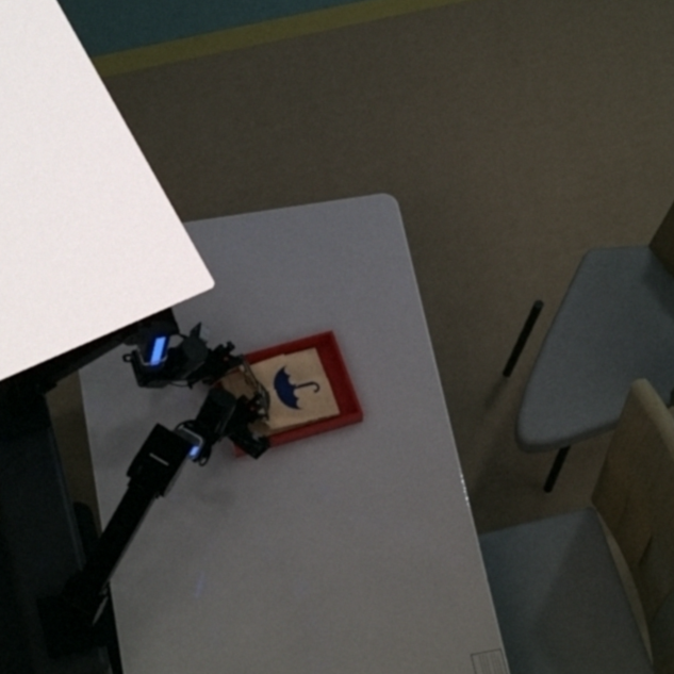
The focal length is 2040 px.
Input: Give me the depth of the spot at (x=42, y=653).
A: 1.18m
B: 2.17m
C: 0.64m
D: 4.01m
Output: D
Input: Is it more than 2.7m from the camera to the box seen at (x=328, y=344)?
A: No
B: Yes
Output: B
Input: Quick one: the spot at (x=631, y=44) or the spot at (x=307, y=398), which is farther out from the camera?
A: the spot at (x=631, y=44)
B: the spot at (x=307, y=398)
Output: A
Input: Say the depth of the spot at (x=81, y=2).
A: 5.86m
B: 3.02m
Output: A
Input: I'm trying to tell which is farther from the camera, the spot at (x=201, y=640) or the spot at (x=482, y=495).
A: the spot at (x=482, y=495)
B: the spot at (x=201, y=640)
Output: A
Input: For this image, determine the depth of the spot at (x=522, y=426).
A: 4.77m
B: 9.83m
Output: A
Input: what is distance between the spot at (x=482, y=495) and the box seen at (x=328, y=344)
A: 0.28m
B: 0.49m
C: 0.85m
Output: C
